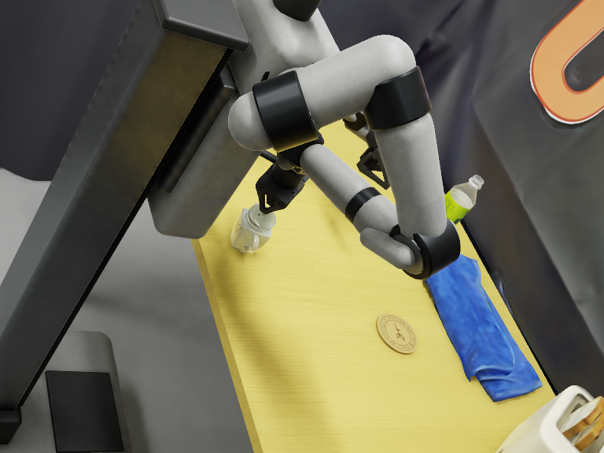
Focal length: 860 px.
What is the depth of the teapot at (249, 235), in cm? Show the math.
True size: about 6.8 cm
Opposite edges: (235, 223), (262, 246)
Size in pixels = sqrt((262 - 235)^2 + (246 - 223)^2) = 35 px
Distance from the camera = focal length * true size / size in pixels = 860 * 6.8 / 35 = 167.1 cm
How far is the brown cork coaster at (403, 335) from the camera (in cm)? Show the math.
True size: about 9.8 cm
Opposite edges: (379, 316), (414, 351)
Size in pixels = sqrt((414 - 379)^2 + (351 - 316)^2) = 49 px
Distance from the camera = focal length * true size / size in pixels = 860 * 9.8 / 49 = 172.0 cm
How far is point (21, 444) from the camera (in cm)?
173.6
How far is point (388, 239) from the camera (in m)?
1.22
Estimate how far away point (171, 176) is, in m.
1.30
